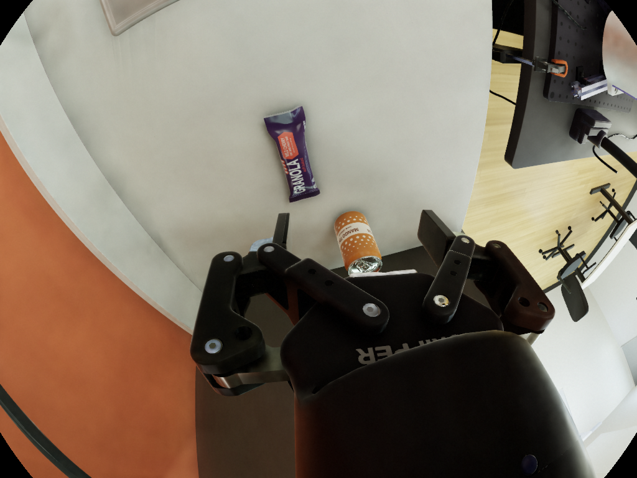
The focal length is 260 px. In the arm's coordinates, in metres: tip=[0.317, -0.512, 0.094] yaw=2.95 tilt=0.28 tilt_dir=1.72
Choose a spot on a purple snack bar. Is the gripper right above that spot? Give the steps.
Purple snack bar: pixel (289, 147)
Going straight down, the gripper lands at: (315, 118)
Offset right in the picture ~ -0.035 m
Offset up in the picture ~ -0.029 m
Picture right, in the arm's axes = (cos(yaw), sin(yaw)) = (cos(2.95), sin(2.95)) = (-0.982, 0.190)
Picture up, in the arm's axes = (-sin(yaw), cos(yaw)) = (-0.190, -0.982)
Move = offset right * picture right + offset up * picture up = -0.035 * (-0.982, 0.190) + (-0.029) * (-0.190, -0.982) = (0.040, 0.022) m
New position = tip + move = (0.317, -0.512) + (0.040, 0.022) = (0.357, -0.490) m
Distance to move = sqrt(0.040**2 + 0.022**2) = 0.046 m
Lined up (within 0.02 m)? 0.046 >= 0.02, so no
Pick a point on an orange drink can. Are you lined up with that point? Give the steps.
Orange drink can: pixel (366, 252)
Going straight down, the gripper lands at: (315, 118)
Offset right in the picture ~ 0.058 m
Offset up in the picture ~ -0.160 m
Picture right, in the arm's axes = (cos(yaw), sin(yaw)) = (cos(2.95), sin(2.95)) = (-0.982, 0.190)
Picture up, in the arm's axes = (-sin(yaw), cos(yaw)) = (-0.190, -0.982)
Move = offset right * picture right + offset up * picture up = 0.058 * (-0.982, 0.190) + (-0.160) * (-0.190, -0.982) = (-0.027, 0.168) m
New position = tip + move = (0.317, -0.512) + (-0.027, 0.168) = (0.290, -0.344) m
Distance to move = sqrt((-0.027)**2 + 0.168**2) = 0.170 m
Lined up (within 0.02 m)? 0.170 >= 0.02, so no
